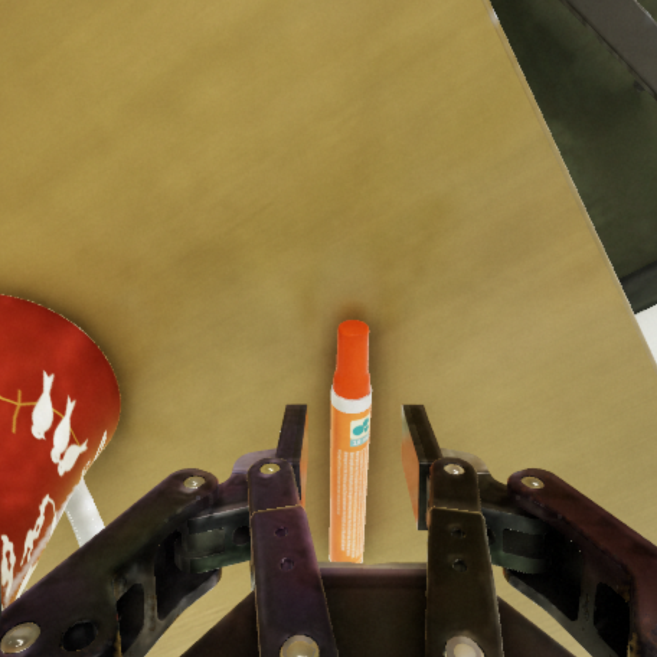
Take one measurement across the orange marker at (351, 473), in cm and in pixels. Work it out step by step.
True size ≈ 1.6 cm
Edges: (330, 473), (367, 474)
Size in the image = sqrt((367 - 330)^2 + (474 - 473)^2) = 37 px
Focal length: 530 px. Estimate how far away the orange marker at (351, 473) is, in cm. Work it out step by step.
Depth = focal length * true size / size in the image = 530 * 1.6 / 37 = 22.9 cm
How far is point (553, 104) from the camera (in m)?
0.897
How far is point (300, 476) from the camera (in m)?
0.145
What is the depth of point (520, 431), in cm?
23.6
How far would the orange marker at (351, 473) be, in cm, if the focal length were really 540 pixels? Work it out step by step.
Depth = focal length * true size / size in the image = 540 * 1.6 / 37 = 23.4 cm
